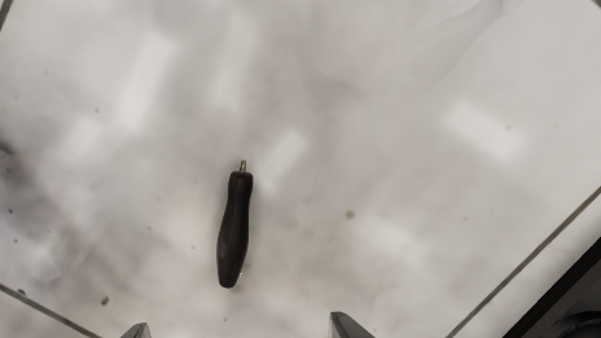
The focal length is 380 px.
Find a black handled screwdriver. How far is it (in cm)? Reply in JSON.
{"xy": [226, 262], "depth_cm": 27.3}
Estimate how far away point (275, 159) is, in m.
0.271
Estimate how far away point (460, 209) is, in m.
0.279
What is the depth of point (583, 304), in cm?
27.3
